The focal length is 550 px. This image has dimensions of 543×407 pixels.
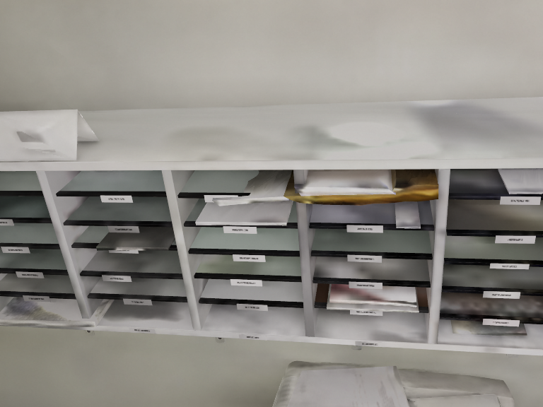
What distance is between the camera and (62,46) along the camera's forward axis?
125.8 centimetres

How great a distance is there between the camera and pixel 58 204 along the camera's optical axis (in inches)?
43.47

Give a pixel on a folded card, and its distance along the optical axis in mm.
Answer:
(52, 130), 1052 mm

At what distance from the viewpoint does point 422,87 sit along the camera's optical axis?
116.6cm

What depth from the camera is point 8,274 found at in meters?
1.319

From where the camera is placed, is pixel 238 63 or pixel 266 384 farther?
pixel 266 384

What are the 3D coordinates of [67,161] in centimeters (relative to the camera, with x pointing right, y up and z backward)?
(-38.5, 7.9, -104.0)

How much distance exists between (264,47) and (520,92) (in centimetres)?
54.0

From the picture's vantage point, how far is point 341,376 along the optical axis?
1343 mm

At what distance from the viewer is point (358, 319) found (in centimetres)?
117.7

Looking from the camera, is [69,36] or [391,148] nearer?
[391,148]

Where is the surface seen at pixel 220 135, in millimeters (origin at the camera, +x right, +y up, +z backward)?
(-101, 136, -1096)

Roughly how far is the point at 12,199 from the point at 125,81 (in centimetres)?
36.9

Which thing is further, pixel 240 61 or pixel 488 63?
pixel 240 61

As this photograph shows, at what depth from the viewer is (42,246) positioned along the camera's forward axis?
1165mm

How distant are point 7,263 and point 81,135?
1.205ft

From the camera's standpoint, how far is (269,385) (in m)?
1.664

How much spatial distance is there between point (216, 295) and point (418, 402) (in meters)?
0.537
